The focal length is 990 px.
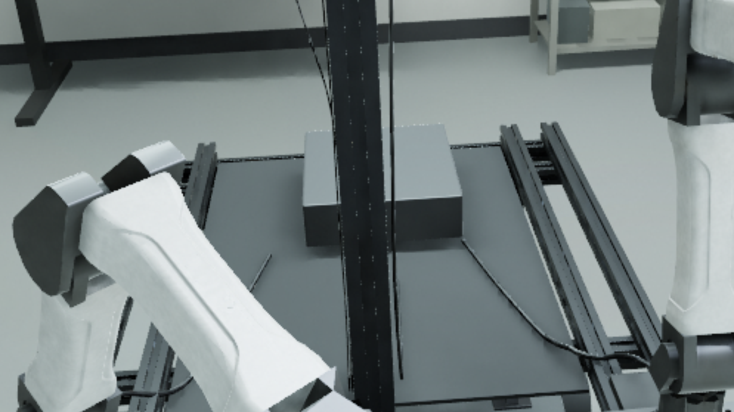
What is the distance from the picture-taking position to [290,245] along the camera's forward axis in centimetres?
144.7

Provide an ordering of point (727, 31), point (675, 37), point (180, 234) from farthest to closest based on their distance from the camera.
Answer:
1. point (675, 37)
2. point (727, 31)
3. point (180, 234)

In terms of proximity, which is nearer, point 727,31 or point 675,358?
point 727,31

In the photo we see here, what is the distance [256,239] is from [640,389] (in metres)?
0.627

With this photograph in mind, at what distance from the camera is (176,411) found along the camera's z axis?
1.133 m

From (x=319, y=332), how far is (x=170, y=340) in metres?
0.623

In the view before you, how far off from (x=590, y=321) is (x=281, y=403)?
2.299 feet

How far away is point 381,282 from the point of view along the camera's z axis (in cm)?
103.4

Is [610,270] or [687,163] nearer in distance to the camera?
[687,163]

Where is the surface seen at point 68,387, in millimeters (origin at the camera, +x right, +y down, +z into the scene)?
(-250, 152, 834)

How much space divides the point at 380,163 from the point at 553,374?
367 mm

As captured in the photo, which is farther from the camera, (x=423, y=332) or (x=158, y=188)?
(x=423, y=332)

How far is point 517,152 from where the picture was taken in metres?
1.639

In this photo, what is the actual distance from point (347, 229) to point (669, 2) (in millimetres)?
380

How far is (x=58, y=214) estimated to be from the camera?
63.9 centimetres

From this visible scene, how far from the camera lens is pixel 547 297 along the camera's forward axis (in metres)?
1.294

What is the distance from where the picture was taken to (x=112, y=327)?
2.633 ft

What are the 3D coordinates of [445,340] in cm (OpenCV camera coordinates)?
(9.7, 16.7, 122.3)

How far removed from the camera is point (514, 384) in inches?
44.90

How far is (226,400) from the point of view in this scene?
0.596 meters

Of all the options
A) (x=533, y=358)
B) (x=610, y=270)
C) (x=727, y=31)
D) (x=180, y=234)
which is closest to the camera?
(x=180, y=234)

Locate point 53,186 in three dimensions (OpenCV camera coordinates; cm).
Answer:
(-19.8, -1.2, 63.2)

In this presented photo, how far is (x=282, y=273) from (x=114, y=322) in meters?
0.588
